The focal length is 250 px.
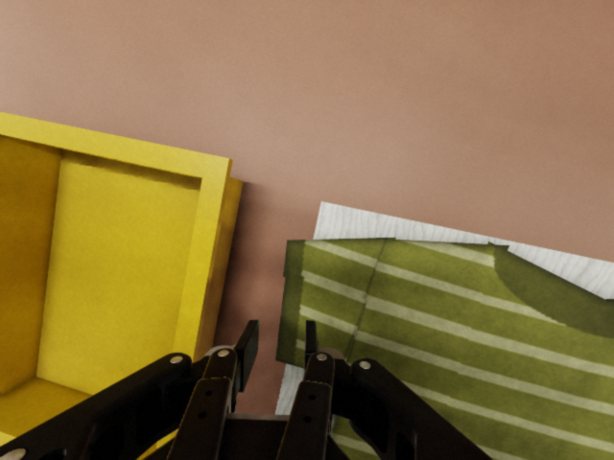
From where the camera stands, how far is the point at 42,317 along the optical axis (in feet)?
1.125

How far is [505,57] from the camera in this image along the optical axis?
0.835 feet

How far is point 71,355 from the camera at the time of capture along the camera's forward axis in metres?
0.342

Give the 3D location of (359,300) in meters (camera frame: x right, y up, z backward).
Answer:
(0.039, -0.052, -0.182)

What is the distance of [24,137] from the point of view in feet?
0.805

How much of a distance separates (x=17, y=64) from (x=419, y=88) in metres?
0.509

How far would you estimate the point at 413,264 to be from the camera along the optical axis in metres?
0.176

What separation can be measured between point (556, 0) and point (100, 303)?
0.623 metres

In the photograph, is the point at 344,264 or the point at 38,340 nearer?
the point at 344,264

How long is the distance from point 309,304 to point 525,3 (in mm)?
364

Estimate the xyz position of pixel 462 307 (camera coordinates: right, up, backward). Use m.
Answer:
(0.110, -0.054, -0.174)

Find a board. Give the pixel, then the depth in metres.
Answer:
(332, 222), 0.186 metres

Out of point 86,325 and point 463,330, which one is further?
point 86,325

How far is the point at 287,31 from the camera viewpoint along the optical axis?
0.917 feet

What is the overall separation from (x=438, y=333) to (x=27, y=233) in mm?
462

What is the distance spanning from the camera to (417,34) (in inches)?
10.36

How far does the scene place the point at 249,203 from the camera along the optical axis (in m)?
0.299

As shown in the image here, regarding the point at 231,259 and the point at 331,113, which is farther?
the point at 231,259
